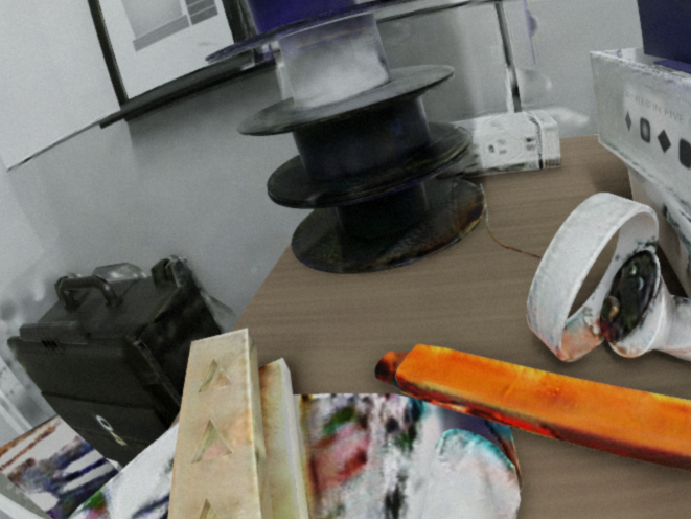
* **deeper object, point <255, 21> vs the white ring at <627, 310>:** point <255, 21>
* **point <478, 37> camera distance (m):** 0.493
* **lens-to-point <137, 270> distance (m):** 0.887
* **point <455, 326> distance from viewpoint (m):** 0.281
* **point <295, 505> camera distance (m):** 0.180
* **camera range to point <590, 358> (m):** 0.221
